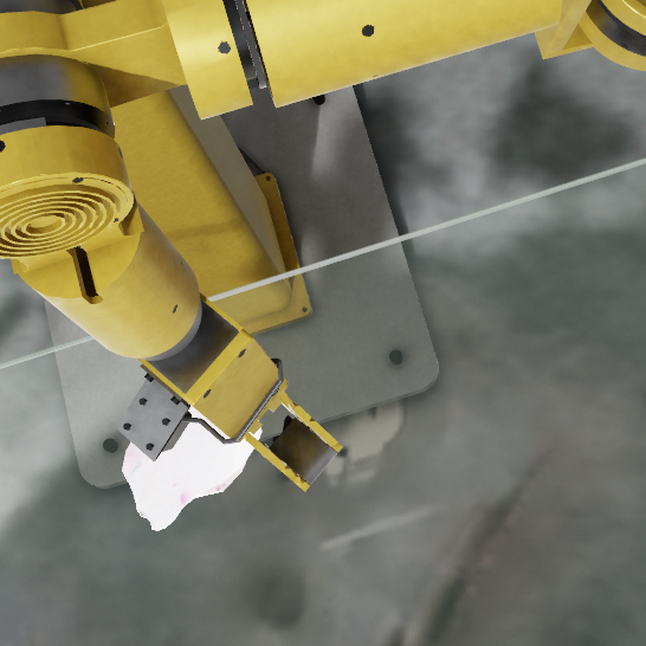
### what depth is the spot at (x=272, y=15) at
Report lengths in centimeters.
~44.8 centimetres

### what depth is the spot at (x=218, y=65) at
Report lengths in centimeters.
~45.6 centimetres

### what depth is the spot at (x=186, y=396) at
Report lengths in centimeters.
~59.6 centimetres

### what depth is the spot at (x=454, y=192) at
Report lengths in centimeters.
~170.3 centimetres

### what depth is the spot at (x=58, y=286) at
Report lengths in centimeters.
~49.9 centimetres

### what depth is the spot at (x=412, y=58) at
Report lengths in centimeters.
~47.1 centimetres

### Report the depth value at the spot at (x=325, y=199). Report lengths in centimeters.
~169.5 centimetres

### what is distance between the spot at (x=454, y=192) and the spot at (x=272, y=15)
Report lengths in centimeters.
~126.9 centimetres

